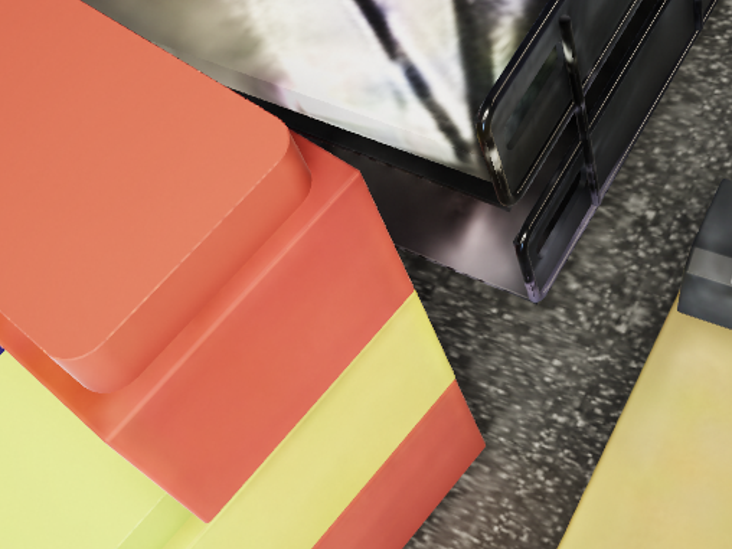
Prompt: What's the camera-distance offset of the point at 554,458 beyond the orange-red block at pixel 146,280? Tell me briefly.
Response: 17.7 centimeters behind.

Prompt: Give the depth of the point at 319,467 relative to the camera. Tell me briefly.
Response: About 35.4 centimeters from the camera.

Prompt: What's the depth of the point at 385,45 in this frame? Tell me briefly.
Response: About 44.2 centimeters.

